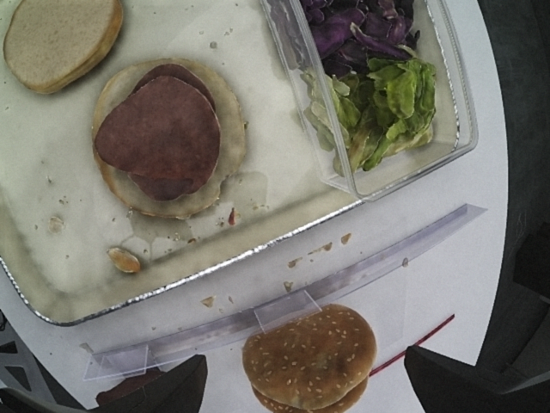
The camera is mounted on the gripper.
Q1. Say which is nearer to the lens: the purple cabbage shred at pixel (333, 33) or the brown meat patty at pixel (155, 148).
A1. the brown meat patty

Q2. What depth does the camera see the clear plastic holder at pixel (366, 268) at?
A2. 20.4 centimetres

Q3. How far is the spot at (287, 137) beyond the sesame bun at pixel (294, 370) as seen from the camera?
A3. 4.2 centimetres

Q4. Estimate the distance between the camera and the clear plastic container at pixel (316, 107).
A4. 14.2 centimetres

